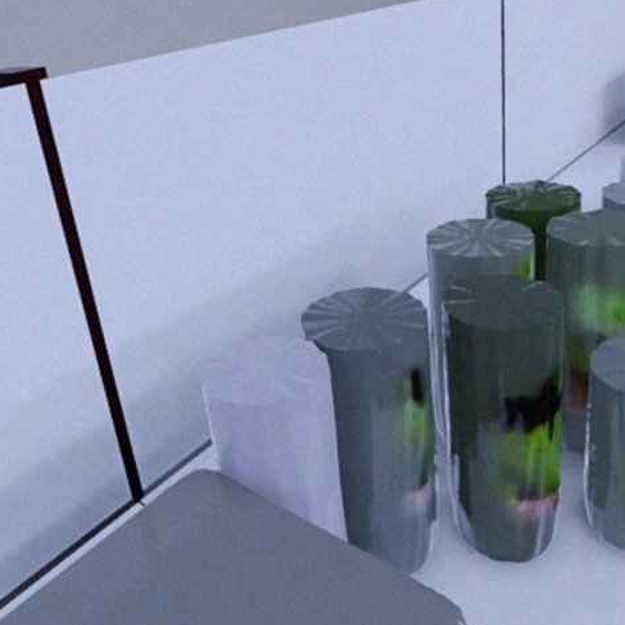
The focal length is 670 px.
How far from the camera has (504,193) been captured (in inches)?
29.03

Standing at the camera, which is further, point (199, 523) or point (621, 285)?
point (621, 285)

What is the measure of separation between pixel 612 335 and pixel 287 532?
1.208 ft

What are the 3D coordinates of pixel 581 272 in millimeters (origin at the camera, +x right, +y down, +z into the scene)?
(242, -38, 607)

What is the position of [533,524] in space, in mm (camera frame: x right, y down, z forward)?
(180, 170, 577)

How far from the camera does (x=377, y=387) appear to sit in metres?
0.50

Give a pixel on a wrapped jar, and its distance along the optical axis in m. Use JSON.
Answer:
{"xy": [624, 388], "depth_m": 0.527}

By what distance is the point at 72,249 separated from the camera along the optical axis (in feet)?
1.91

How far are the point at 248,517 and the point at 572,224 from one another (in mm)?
408

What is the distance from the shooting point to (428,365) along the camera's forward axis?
53.2cm

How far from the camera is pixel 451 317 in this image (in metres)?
0.52

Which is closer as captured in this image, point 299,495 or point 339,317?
point 299,495

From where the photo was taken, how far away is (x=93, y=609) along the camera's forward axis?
15.49 inches

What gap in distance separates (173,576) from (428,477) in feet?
0.78

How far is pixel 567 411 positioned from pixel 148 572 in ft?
1.46

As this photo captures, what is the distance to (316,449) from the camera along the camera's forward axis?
476 millimetres

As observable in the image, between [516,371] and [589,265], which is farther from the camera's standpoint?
[589,265]

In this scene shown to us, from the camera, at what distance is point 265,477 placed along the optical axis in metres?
0.47
